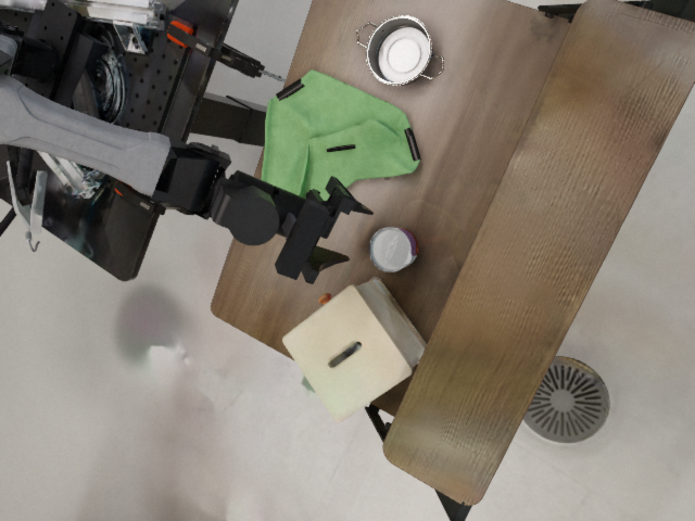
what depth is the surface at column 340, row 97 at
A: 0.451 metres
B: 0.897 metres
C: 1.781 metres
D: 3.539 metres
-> B: 0.897 metres
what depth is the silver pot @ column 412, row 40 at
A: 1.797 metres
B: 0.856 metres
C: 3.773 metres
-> B: 0.856 metres
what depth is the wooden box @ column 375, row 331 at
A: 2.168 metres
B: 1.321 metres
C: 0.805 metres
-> C: 0.805 metres
